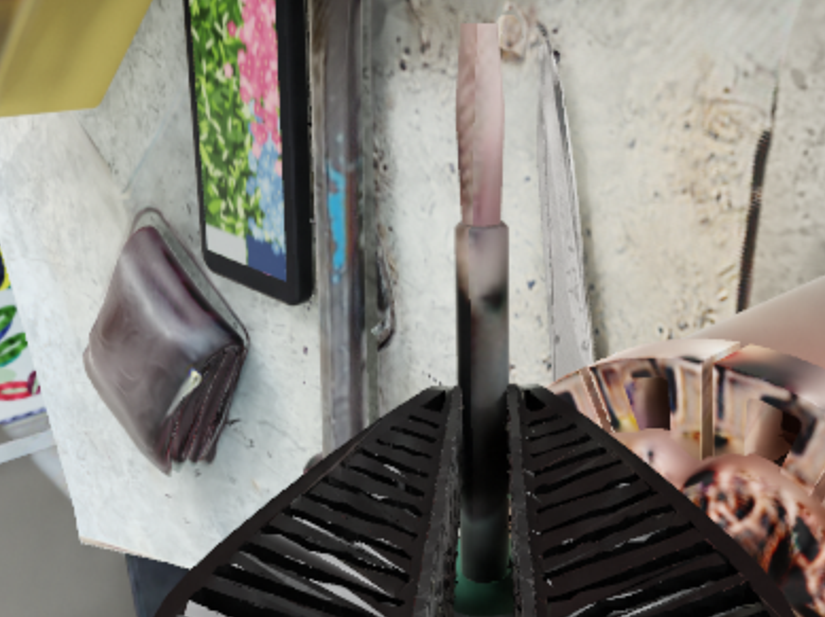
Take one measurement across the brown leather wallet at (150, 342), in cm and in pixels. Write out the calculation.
True span ≈ 9.4 cm
Endpoints: (108, 288), (218, 429)
Span in pixels = √((218 - 108)² + (429 - 288)²) = 179 px
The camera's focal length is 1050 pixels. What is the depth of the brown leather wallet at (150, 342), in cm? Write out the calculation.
Depth = focal length × true span / span in pixels = 1050 × 9.4 / 179 = 55.1 cm
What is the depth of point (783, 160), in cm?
30.4
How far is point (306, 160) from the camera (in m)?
0.451
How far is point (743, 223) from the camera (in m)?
0.318
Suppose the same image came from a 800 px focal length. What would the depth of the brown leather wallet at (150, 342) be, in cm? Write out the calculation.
Depth = focal length × true span / span in pixels = 800 × 9.4 / 179 = 42.0 cm
